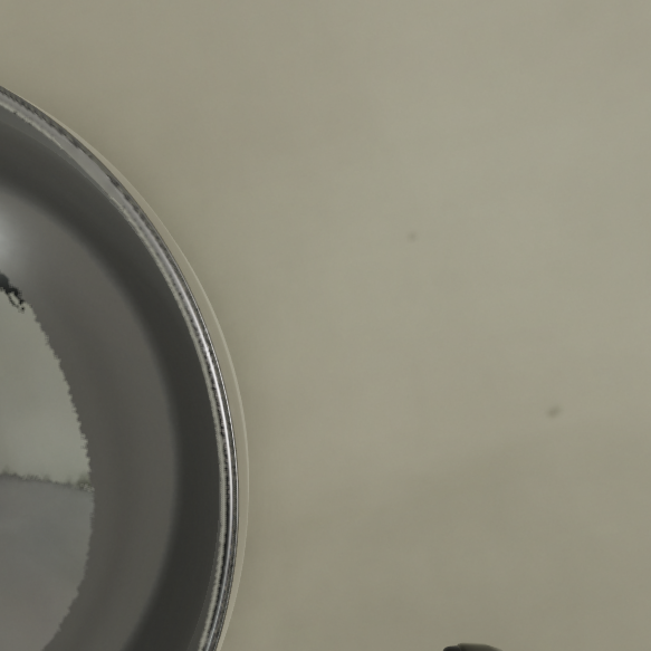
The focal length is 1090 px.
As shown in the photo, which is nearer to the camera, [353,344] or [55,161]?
[55,161]

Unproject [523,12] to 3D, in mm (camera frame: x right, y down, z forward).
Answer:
(39, -61, 214)

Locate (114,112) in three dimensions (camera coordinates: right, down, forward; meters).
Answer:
(-0.044, -0.044, 0.223)

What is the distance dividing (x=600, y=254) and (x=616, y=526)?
0.053 meters

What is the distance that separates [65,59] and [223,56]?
3.4 centimetres

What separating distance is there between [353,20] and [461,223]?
0.046 m

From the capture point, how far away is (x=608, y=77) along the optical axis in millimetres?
212

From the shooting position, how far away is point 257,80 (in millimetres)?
220

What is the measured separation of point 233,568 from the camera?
0.155 m

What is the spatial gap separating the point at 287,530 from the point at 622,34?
0.387ft

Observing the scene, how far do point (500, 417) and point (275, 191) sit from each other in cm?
6.4

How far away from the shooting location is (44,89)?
0.225 metres

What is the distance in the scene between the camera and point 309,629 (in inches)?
8.70

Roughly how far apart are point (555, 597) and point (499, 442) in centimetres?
3.2

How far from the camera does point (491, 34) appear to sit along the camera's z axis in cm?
21.5

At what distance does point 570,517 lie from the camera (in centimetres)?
21.5

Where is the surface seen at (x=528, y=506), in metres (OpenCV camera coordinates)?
(0.040, 0.035, 0.216)

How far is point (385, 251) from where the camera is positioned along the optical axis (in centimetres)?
21.8

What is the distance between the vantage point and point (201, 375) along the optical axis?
0.616 feet
